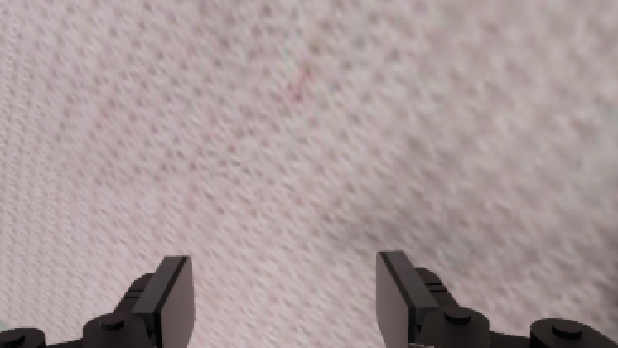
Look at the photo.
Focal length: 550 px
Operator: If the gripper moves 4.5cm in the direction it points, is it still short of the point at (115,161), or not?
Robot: Yes
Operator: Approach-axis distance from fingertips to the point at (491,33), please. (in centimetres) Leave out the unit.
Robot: 0.9
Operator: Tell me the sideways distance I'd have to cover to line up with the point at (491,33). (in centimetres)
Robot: right 5.4
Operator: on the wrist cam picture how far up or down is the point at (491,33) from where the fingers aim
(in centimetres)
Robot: up 7.0
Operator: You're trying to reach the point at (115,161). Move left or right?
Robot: left
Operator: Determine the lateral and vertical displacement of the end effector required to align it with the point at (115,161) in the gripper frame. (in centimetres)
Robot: left 7.2 and up 1.9
